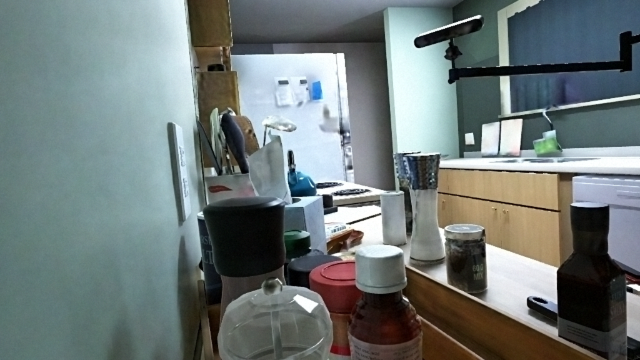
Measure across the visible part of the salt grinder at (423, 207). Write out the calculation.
Real size ~ 19.1 cm
Edge pixels: (421, 153), (426, 265)
Size in the image = sqrt((426 - 421)**2 + (265 - 153)**2) = 112 px
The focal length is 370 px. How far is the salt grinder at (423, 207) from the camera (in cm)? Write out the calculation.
Distance = focal length * real size / size in the image = 370 * 19.1 / 112 = 63.1 cm
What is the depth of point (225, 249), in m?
0.222
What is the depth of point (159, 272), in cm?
29.2
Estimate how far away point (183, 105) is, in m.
0.584
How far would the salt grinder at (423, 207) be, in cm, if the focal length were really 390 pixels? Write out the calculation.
Distance = focal length * real size / size in the image = 390 * 19.1 / 112 = 66.5 cm
